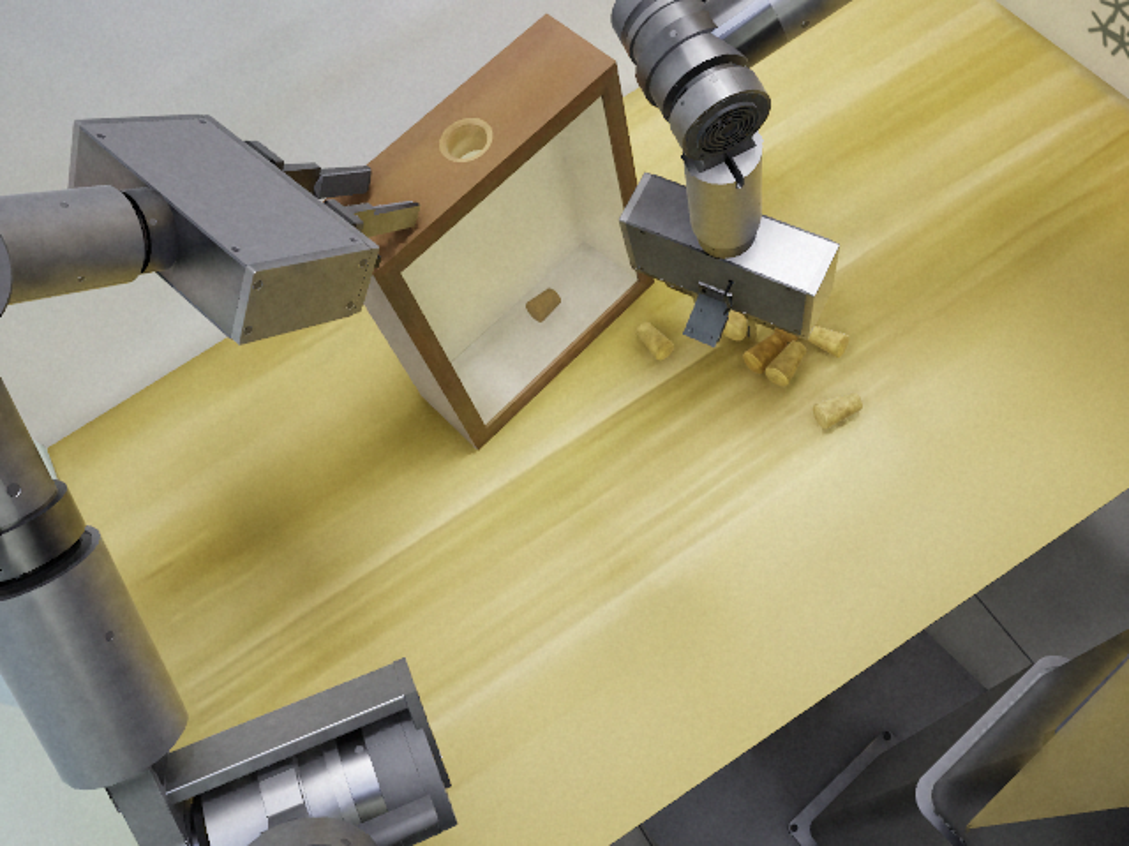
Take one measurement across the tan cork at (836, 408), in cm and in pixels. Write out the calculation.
Physical size ≈ 4.1 cm
Endpoints: (815, 419), (860, 396)
Size in the image = √((860 − 815)² + (419 − 396)²) = 51 px
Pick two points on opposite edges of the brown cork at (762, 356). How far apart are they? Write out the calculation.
Physical size ≈ 3.9 cm
Endpoints: (748, 366), (786, 340)
Size in the image = √((786 − 748)² + (366 − 340)²) = 46 px
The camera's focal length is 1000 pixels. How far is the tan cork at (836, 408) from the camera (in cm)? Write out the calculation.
Distance from the camera = focal length × physical size / size in the image = 1000 × 4.1 / 51 = 80.4 cm
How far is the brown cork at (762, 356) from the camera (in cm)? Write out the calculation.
Distance from the camera = focal length × physical size / size in the image = 1000 × 3.9 / 46 = 84.8 cm
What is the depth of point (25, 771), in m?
0.620
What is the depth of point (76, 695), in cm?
42.4
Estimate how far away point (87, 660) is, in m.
0.422
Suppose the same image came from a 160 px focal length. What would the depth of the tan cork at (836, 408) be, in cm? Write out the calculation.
Distance from the camera = focal length × physical size / size in the image = 160 × 4.1 / 51 = 12.9 cm
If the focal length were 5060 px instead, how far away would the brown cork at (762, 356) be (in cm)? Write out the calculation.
Distance from the camera = focal length × physical size / size in the image = 5060 × 3.9 / 46 = 429.0 cm
